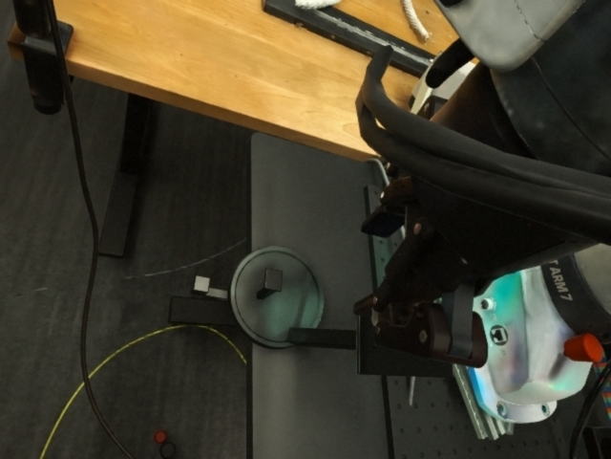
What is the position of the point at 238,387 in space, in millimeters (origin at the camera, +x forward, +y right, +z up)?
(1098, -190, -446)

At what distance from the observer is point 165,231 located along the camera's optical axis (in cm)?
117.2

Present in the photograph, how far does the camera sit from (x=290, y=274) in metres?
0.452

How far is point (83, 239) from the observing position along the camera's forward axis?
1061mm

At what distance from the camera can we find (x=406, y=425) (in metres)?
0.443

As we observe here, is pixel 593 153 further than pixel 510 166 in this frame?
Yes

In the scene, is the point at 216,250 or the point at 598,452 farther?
the point at 216,250

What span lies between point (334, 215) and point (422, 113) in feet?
1.022

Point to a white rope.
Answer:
(408, 4)

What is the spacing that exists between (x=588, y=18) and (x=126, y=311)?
113.4 cm

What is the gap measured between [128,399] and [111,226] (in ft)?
1.488

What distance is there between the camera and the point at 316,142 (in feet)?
1.935

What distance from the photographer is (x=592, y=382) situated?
645 mm

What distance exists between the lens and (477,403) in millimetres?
475

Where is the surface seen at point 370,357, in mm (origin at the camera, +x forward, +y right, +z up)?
(365, 61, -120)

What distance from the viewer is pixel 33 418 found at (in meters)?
0.875

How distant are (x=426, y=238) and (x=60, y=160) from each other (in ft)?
4.000

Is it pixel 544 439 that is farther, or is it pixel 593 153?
pixel 544 439
